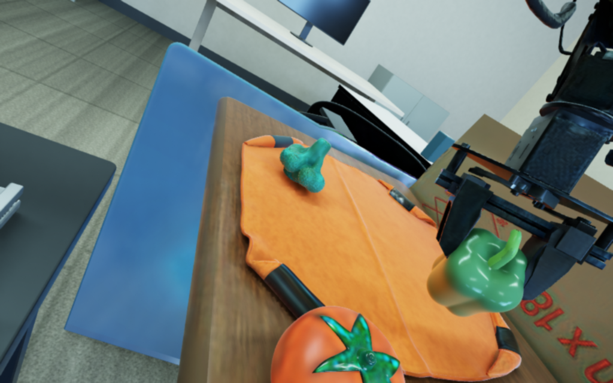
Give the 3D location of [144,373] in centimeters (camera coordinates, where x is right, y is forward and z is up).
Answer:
(-41.1, 82.3, -46.1)

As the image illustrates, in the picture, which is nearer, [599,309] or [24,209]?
[24,209]

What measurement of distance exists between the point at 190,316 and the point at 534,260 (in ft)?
0.628

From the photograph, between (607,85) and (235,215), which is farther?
(235,215)

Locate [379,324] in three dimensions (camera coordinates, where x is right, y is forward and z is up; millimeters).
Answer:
(50, 224, -92)

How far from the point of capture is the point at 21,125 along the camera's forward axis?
1.251 m

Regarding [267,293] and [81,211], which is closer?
[267,293]

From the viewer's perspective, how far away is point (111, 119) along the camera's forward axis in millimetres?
1611

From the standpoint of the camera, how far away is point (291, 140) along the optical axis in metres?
0.395

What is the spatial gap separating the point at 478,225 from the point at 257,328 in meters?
0.380

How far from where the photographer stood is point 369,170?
0.524m

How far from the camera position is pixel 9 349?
0.164 meters

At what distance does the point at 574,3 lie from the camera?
0.578ft

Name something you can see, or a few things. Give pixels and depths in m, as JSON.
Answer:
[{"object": "teal-green vegetable", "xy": [307, 163], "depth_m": 0.314}, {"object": "green bell pepper", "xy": [466, 289], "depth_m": 0.180}]

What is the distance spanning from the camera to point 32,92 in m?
1.443

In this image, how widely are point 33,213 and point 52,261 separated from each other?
4.5 cm

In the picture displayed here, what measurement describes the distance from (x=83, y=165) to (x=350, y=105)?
1.386 m

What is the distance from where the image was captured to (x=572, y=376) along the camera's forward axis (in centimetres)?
30.4
